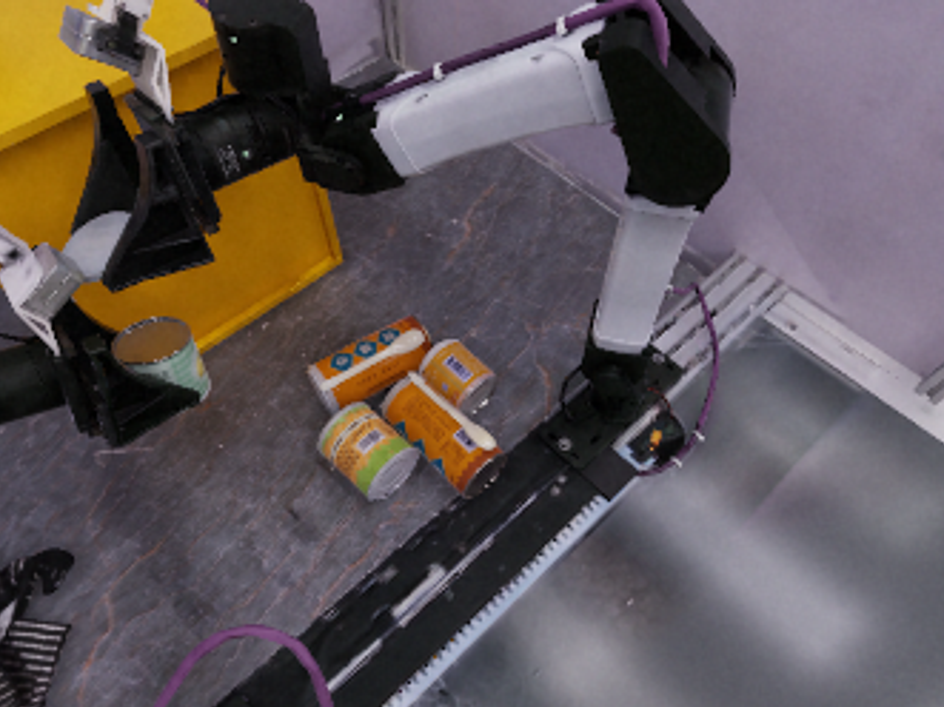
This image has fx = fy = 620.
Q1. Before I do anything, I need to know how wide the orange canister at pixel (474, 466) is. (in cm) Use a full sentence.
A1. The real width of the orange canister at pixel (474, 466) is roughly 6.3 cm.

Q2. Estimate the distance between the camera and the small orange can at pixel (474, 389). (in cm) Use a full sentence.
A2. The camera is separated from the small orange can at pixel (474, 389) by 72.1 cm.

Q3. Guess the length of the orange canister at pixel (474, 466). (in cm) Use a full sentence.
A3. In the real world, the longest dimension of the orange canister at pixel (474, 466) is about 14.7 cm.

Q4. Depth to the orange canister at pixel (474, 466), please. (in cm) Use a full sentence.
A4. The range from the camera to the orange canister at pixel (474, 466) is 66.1 cm.

